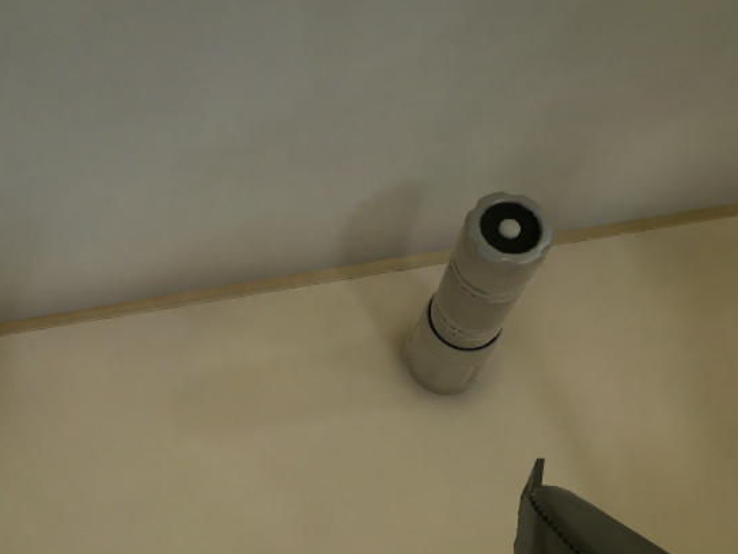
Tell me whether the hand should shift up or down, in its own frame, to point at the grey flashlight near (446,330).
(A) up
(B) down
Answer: (B)
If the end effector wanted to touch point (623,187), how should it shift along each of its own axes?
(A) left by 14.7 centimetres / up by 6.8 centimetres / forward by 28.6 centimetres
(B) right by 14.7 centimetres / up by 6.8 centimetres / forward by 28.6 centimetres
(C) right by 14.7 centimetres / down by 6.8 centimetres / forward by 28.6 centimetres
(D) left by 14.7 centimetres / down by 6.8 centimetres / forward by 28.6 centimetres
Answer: (C)
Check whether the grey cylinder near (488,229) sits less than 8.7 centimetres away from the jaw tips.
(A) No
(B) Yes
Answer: (A)
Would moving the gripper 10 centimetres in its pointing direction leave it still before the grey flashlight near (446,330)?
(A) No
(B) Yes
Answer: (B)
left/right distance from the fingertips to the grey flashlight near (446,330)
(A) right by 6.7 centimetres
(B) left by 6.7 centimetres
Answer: (A)
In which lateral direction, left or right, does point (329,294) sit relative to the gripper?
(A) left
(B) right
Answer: (B)
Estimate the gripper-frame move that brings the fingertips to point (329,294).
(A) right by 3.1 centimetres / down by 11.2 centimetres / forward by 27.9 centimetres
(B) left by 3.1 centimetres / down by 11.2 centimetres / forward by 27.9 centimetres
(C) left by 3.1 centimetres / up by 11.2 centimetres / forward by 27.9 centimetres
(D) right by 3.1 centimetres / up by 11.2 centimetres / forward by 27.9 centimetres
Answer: (A)
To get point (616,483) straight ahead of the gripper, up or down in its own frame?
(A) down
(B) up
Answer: (A)
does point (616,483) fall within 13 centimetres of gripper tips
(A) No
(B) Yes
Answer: (A)
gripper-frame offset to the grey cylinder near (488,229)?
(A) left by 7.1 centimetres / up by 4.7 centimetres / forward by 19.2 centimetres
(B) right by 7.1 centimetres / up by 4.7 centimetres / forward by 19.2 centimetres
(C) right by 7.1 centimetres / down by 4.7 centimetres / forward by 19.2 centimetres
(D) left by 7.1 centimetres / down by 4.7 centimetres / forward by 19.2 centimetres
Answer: (C)
